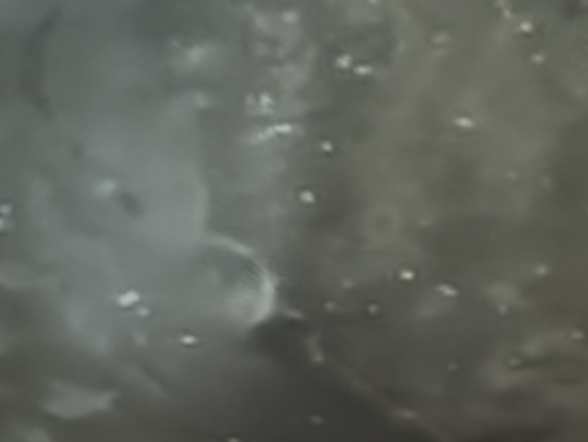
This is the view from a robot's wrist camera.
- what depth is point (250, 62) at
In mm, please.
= 243
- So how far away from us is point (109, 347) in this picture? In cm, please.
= 27.5
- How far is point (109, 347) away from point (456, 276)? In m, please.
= 0.060
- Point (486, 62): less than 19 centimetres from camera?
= No
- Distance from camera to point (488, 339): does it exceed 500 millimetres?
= No
